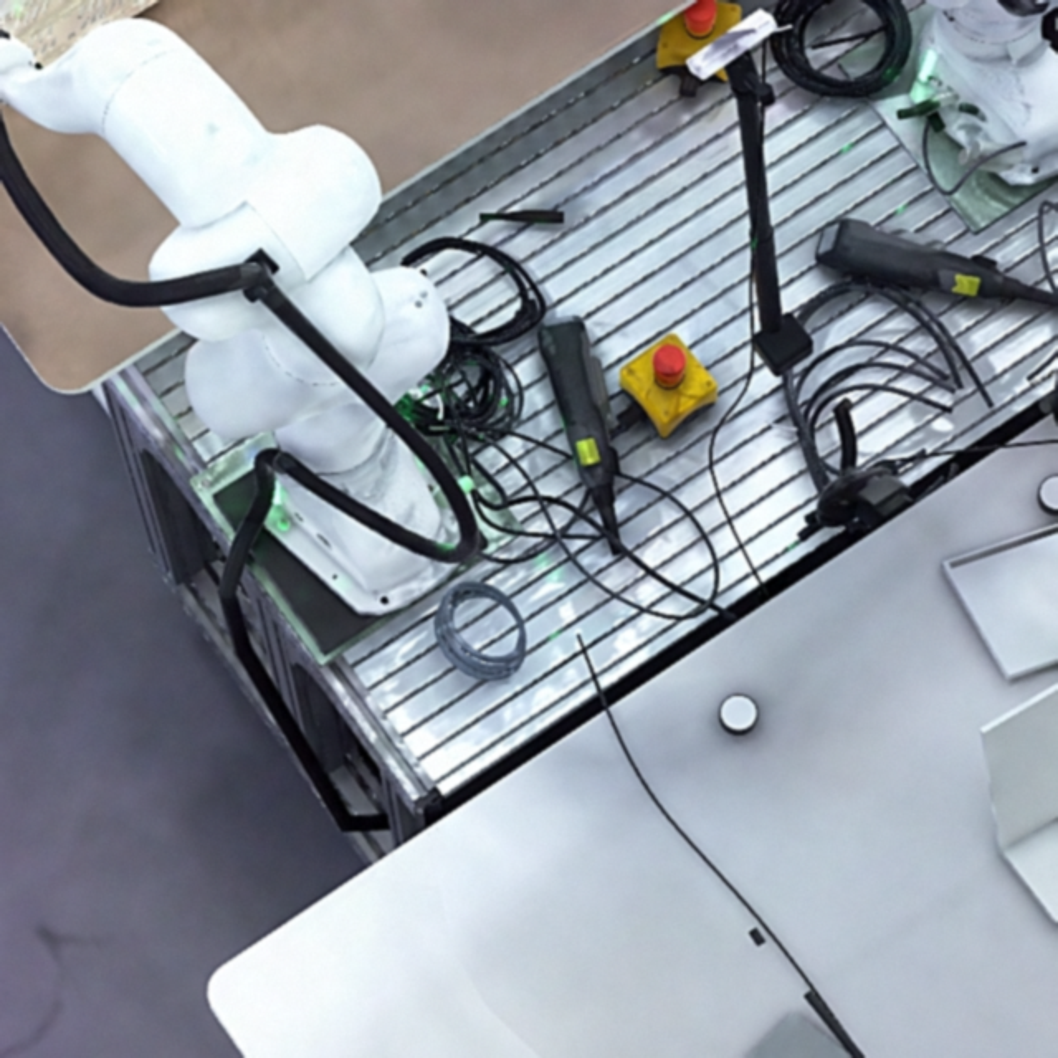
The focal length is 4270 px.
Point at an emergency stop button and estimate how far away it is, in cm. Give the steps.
Location: (671, 397)
Endpoints: (618, 421), (699, 363)
Size in the image = √((699 - 618)² + (421 - 363)²) = 100 px
True size ≈ 10.2 cm
Depth = focal length × true size / size in the image = 4270 × 10.2 / 100 = 435.5 cm
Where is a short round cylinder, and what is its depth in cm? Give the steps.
Location: (739, 718)
Endpoints: (738, 694), (738, 735)
Size in the image = 735 - 694 = 41 px
True size ≈ 4.1 cm
Depth = focal length × true size / size in the image = 4270 × 4.1 / 41 = 427.0 cm
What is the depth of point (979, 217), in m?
4.476
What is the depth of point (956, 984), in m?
4.075
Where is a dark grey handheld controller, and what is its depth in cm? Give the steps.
Location: (594, 453)
Endpoints: (557, 317), (616, 500)
Size in the image = √((616 - 557)² + (500 - 317)²) = 192 px
True size ≈ 20.4 cm
Depth = focal length × true size / size in the image = 4270 × 20.4 / 192 = 453.7 cm
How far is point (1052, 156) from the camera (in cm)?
446.4
